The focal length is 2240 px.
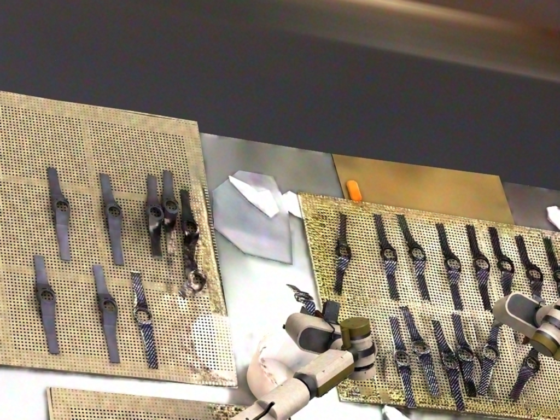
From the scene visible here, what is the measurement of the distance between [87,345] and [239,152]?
65.1cm

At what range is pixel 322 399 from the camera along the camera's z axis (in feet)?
13.90

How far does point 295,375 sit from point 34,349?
556 mm

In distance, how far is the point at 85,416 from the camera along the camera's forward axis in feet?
12.99

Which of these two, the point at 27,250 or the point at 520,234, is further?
the point at 520,234

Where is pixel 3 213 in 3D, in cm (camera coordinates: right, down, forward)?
(-51.3, 0.6, 415.0)

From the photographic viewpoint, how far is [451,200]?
15.458 feet

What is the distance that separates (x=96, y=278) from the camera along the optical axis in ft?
13.62

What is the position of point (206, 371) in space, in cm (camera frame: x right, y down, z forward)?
(-13.6, 29.9, 414.5)

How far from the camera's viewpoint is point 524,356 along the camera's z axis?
4.52m

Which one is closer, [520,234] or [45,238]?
[45,238]

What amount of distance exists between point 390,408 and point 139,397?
0.53m

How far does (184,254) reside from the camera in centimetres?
429.0

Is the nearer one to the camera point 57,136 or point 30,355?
point 30,355

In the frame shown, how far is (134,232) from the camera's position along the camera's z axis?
4.26 metres

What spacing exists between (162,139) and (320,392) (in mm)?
931

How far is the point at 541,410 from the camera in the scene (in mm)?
4457
